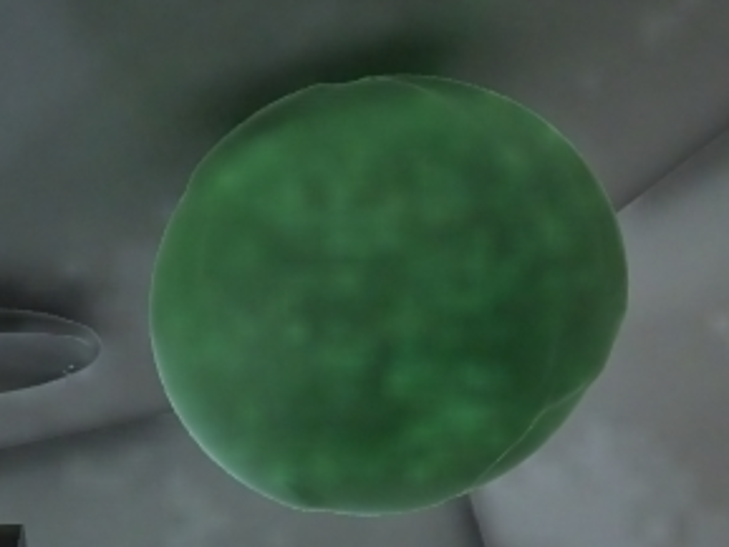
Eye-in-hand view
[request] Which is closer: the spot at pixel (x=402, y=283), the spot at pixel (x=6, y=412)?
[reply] The spot at pixel (x=402, y=283).
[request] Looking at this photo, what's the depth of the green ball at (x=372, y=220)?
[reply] Close to 21.8cm.
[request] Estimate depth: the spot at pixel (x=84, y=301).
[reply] 31.8cm.
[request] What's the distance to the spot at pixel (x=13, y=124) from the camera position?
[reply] I'd estimate 22.6cm.
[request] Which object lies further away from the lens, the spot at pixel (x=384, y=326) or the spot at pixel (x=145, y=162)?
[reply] The more distant is the spot at pixel (x=145, y=162).
